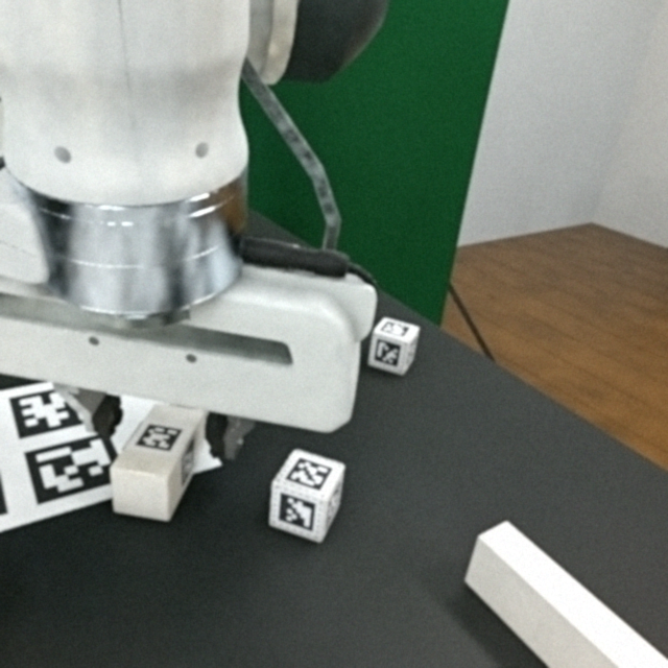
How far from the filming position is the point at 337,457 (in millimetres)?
373

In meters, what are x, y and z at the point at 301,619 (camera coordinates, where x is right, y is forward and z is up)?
(-0.015, 0.270, -0.129)

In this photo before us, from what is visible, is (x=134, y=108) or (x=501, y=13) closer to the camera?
(x=134, y=108)

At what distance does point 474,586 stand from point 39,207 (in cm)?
25.3

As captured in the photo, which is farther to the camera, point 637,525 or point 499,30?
point 499,30

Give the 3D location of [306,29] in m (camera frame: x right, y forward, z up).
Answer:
(-0.012, 0.261, 0.133)

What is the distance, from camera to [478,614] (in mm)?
283

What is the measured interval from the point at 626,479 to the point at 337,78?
1151mm

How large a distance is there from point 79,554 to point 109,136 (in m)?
0.20

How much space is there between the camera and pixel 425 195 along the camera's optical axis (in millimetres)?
1593

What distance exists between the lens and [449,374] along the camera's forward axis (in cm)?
47.8

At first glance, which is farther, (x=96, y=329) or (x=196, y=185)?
(x=96, y=329)

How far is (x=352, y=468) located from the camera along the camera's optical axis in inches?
14.38

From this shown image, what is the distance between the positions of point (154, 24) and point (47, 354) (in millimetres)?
172

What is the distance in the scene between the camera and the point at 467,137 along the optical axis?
1561 millimetres

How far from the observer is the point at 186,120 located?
19.3 cm

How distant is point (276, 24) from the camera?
0.25 m
